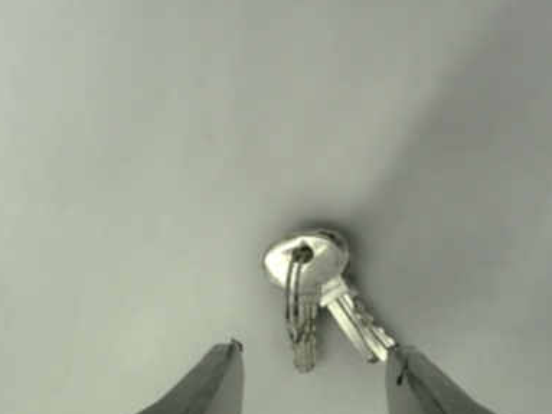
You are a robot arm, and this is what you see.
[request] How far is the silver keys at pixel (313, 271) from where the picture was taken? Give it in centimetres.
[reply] 17.9 cm
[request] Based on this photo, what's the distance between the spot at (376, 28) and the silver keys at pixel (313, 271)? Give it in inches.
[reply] 2.4 in
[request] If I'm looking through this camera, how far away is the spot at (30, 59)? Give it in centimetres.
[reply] 17.2 cm
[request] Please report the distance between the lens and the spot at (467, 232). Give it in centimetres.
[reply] 18.2 cm
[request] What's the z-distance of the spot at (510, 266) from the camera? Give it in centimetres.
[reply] 18.5 cm
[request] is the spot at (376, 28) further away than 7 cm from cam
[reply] yep
